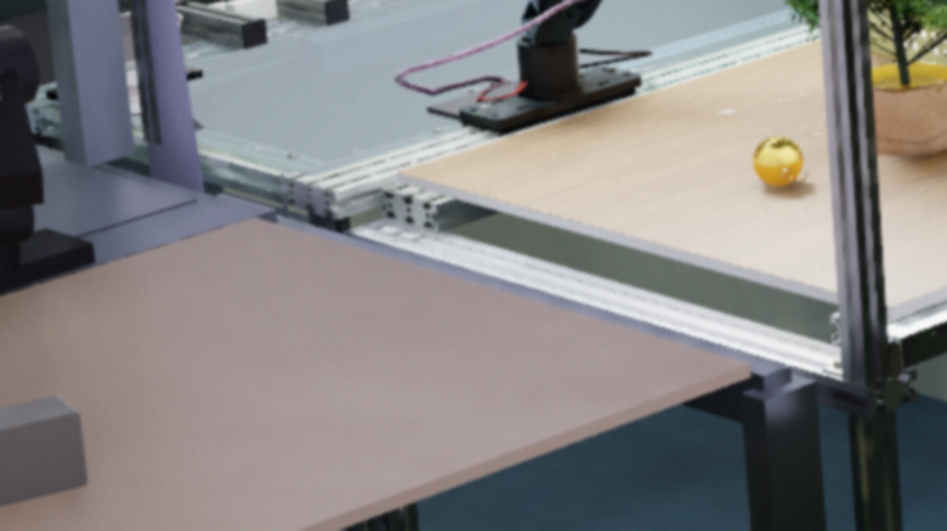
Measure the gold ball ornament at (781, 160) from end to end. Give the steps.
Actual span ≈ 4.9 cm
Edges: (752, 160), (803, 160)
Span in the image = 803 - 752 = 51 px
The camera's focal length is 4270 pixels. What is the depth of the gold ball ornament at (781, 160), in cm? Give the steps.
Distance from the camera = focal length × actual span / span in the image = 4270 × 4.9 / 51 = 410.3 cm
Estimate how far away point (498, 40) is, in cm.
428.6
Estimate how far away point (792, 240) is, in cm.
392.2
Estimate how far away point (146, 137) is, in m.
4.43
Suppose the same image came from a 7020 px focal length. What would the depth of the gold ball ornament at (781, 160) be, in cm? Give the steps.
Distance from the camera = focal length × actual span / span in the image = 7020 × 4.9 / 51 = 674.5 cm
